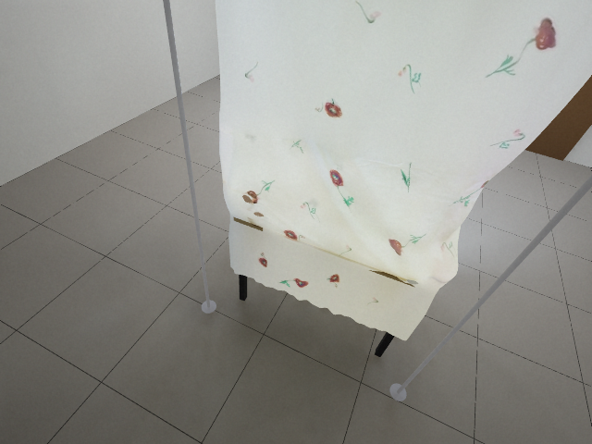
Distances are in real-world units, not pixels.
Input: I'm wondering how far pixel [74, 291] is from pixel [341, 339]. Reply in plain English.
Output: The distance separating pixel [341, 339] and pixel [74, 291] is roughly 5.4 feet.
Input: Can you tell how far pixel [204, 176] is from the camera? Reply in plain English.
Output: Along the camera's viewing axis, pixel [204, 176] is 9.6 feet out.
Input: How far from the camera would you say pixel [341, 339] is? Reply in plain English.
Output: From where the picture was taken, pixel [341, 339] is about 6.4 feet away.
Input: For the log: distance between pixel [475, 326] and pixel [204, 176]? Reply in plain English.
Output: The straight-line distance between pixel [475, 326] and pixel [204, 176] is 7.9 feet.
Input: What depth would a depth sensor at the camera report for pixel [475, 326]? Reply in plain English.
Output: The distance from the camera to pixel [475, 326] is 7.0 feet.
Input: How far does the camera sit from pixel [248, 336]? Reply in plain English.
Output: Measured from the camera, pixel [248, 336] is 6.2 feet away.
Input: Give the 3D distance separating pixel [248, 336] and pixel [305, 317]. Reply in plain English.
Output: distance from pixel [248, 336] to pixel [305, 317] is roughly 1.2 feet
